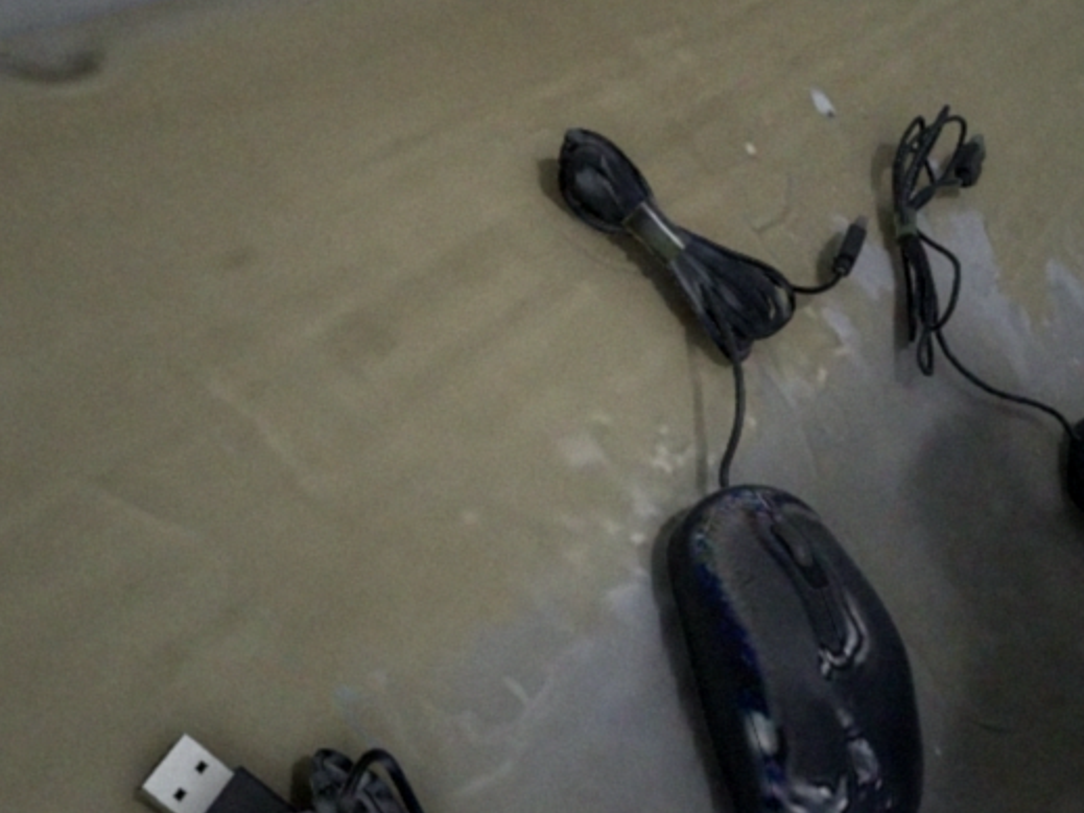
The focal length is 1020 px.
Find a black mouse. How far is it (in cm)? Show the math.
Location: (832, 651)
Edges: (704, 716), (908, 658)
Size in the image = sqrt((908 - 704)**2 + (716 - 658)**2) = 212 px
True size ~ 5.7 cm
Distance from the camera = focal length * true size / size in the image = 1020 * 5.7 / 212 = 27.4 cm
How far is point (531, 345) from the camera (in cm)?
28.4
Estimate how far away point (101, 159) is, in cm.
23.3
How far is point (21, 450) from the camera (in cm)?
20.0
